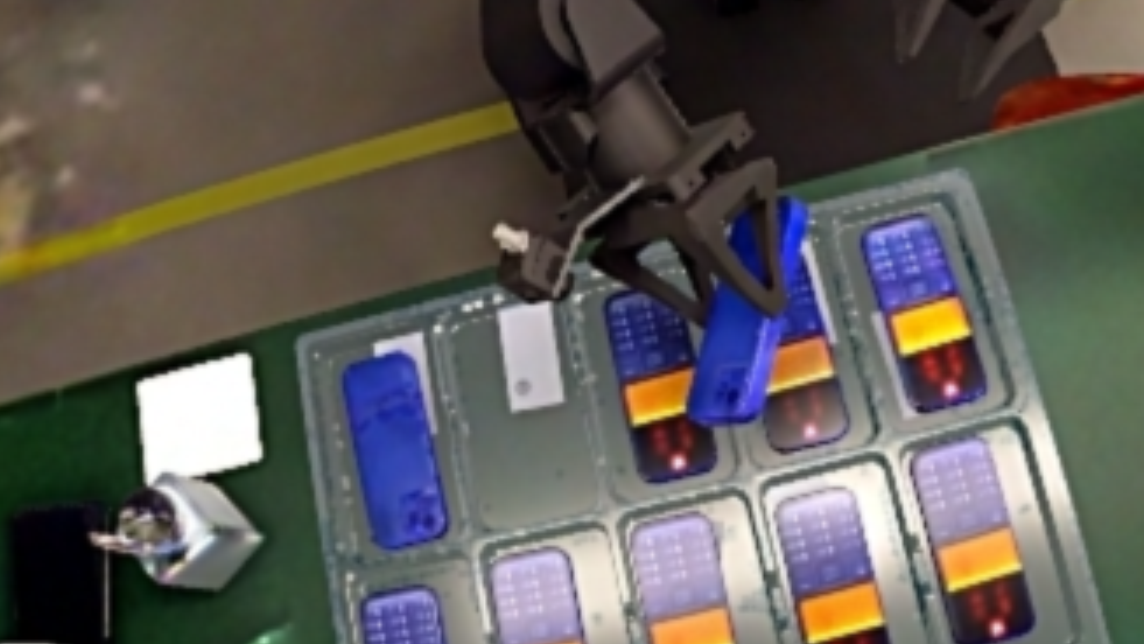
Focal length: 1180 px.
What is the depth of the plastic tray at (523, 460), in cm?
75.0
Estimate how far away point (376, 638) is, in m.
0.72
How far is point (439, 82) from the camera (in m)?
1.73
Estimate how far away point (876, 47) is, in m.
1.37
